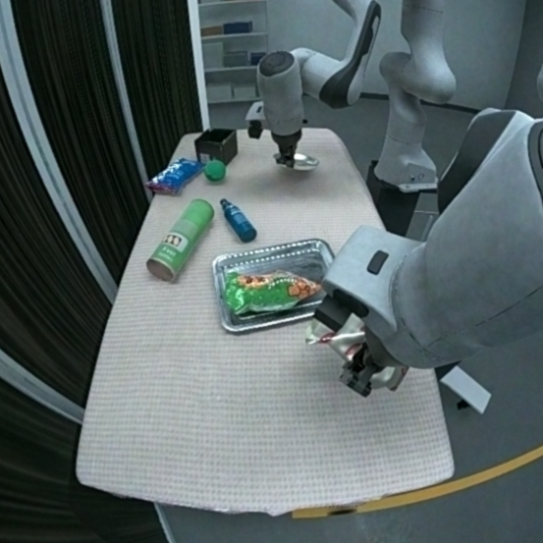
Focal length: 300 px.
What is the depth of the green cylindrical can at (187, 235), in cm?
66.2
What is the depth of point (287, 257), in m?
0.659
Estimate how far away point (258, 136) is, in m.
0.670
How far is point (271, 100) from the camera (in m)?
0.544
